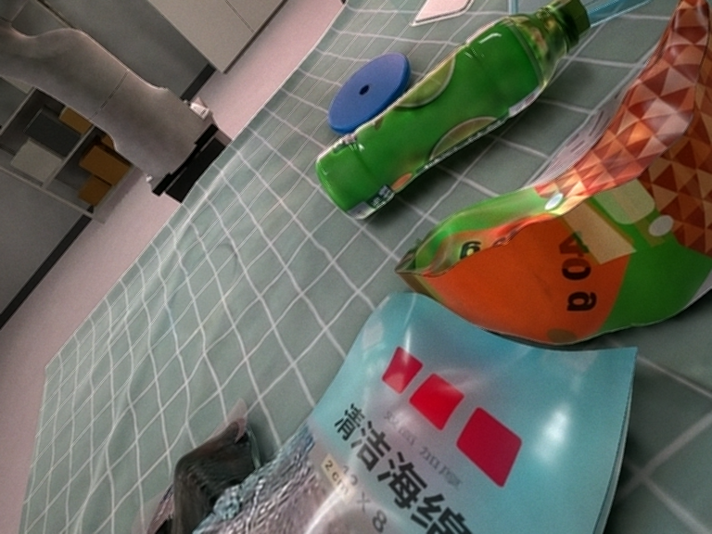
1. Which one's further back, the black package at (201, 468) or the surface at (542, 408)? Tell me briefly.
Farther: the black package at (201, 468)
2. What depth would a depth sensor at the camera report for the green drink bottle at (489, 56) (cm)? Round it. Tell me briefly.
25 centimeters from the camera.
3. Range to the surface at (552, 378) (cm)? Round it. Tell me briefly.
18 centimeters or so.
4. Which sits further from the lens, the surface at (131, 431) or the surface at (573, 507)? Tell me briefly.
Looks like the surface at (131, 431).
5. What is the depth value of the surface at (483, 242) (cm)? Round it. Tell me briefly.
19 centimeters or so.
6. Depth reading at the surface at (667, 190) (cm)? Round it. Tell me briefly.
About 15 centimeters from the camera.
